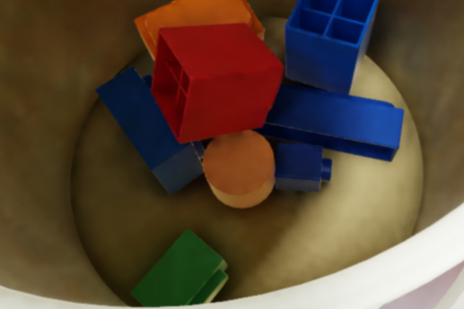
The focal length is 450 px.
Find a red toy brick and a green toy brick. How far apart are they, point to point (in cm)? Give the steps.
Red toy brick: at (216, 83), depth ~ 15.5 cm
Green toy brick: at (189, 278), depth ~ 16.6 cm
Difference across the image ~ 7.3 cm
Depth difference = 16.6 - 15.5 = 1.1 cm
Total distance = sqrt(difference across the image**2 + depth difference**2) = sqrt(7.3**2 + 1.1**2) = 7.4 cm
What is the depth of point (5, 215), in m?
0.138
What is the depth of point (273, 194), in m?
0.196
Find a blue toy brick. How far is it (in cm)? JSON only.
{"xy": [331, 45], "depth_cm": 18.0}
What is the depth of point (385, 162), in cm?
19.8
